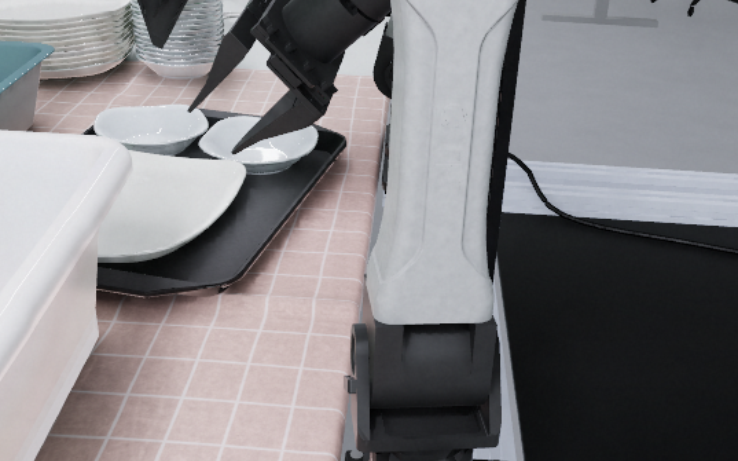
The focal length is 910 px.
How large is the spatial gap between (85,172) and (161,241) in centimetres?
16.3

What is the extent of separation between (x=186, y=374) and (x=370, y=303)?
0.749 ft

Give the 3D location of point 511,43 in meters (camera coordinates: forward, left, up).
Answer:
(0.678, -0.106, 0.138)

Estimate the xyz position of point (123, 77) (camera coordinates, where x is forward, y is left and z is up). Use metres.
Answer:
(1.319, 0.351, 0.218)

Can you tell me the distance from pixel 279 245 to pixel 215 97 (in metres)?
0.459

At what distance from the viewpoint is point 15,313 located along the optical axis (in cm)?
45.8

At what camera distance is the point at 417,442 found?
50.4 cm

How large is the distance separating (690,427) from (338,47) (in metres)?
0.406

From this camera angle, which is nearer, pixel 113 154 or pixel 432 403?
pixel 432 403

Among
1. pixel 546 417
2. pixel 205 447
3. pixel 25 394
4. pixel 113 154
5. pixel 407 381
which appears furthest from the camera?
pixel 546 417

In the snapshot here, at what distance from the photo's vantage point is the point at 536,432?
69.2cm

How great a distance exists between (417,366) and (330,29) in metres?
0.319

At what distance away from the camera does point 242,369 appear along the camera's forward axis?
0.684 m

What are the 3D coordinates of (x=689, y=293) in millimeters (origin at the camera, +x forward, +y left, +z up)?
(899, -318, -63)

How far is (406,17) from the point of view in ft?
1.385

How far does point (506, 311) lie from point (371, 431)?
37.0 centimetres

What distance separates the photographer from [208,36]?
51.33 inches

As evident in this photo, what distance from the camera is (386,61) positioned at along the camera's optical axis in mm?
1012

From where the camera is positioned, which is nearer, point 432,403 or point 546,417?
point 432,403

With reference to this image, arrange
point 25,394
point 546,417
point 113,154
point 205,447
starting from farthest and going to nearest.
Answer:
point 546,417 > point 113,154 > point 205,447 > point 25,394

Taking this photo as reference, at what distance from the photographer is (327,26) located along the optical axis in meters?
0.709

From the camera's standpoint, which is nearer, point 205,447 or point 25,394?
point 25,394

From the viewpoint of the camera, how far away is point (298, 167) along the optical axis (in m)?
1.034
